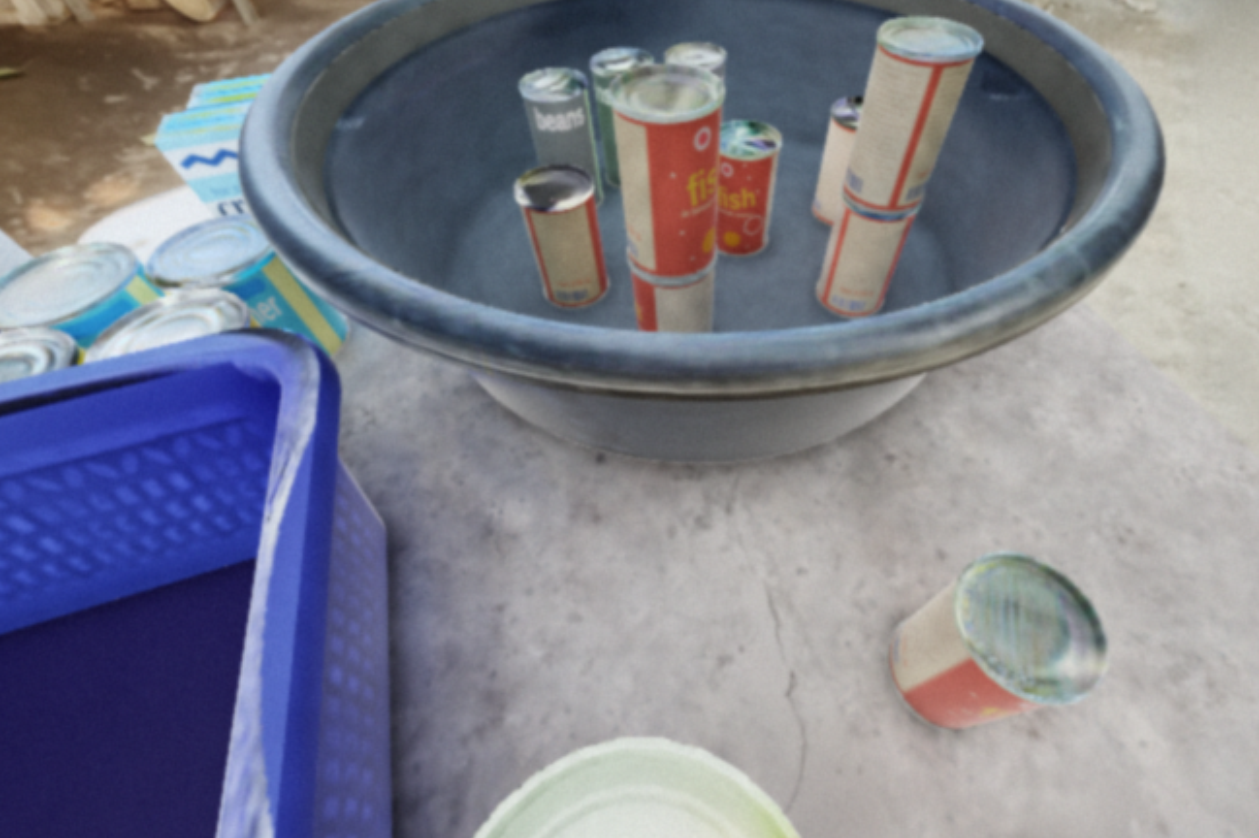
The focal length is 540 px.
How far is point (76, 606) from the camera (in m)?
0.275
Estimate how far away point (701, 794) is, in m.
0.072
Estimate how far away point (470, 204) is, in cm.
47.2
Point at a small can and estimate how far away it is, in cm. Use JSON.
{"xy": [679, 115], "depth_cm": 21.9}
